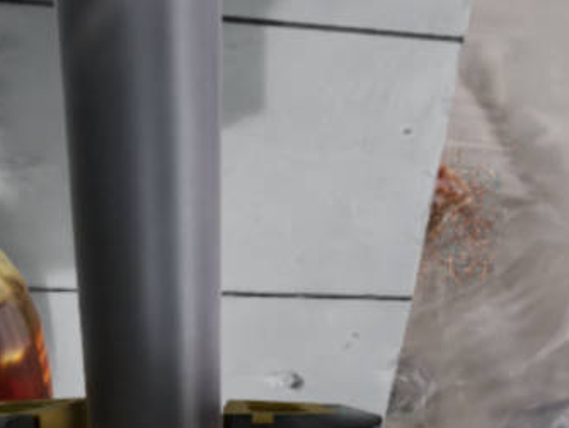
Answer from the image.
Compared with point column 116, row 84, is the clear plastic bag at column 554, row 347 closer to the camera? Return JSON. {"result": false}
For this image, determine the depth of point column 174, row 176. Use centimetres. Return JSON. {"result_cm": 14.8}
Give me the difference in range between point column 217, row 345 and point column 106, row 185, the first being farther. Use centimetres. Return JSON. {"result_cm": 2.5}
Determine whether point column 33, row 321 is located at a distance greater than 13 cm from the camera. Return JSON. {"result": true}
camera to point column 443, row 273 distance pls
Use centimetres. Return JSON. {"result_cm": 66.5}
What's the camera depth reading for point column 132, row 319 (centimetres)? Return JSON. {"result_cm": 15.8}
